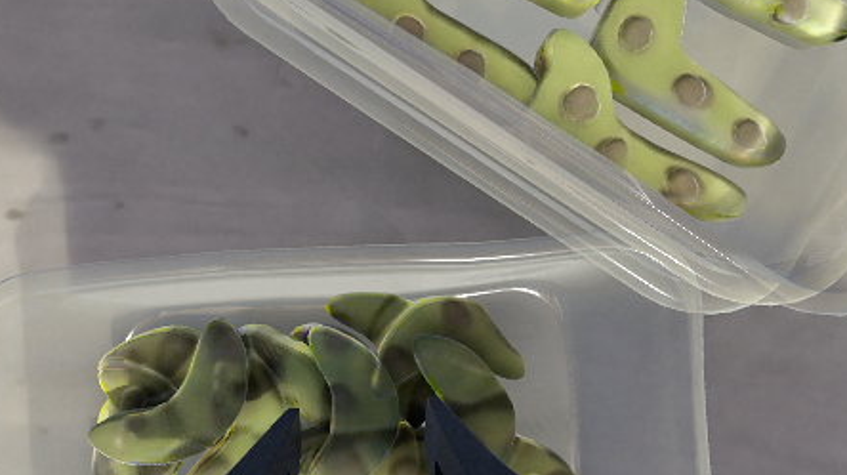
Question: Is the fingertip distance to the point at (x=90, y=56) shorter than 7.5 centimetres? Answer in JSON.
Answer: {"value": false}

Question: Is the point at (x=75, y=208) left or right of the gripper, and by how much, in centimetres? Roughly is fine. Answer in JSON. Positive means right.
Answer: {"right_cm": -10}

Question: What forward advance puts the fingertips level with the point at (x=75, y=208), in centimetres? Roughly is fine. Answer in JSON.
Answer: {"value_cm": 5}

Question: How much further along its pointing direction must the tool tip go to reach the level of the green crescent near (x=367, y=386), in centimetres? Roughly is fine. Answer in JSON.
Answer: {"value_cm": 1}

